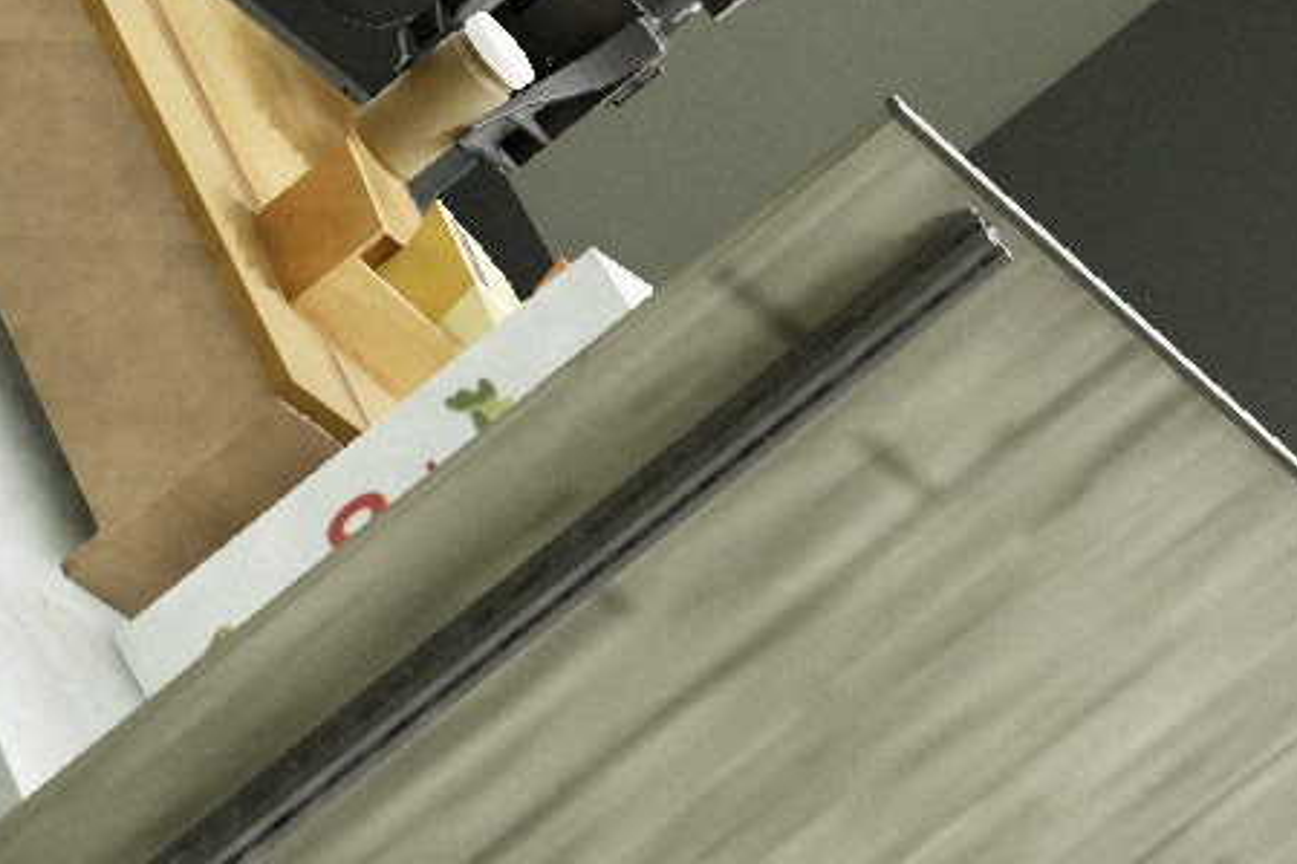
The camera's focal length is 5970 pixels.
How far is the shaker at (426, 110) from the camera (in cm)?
294.5
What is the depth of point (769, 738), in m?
2.54
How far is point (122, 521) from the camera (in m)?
2.65
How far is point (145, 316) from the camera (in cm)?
270.0
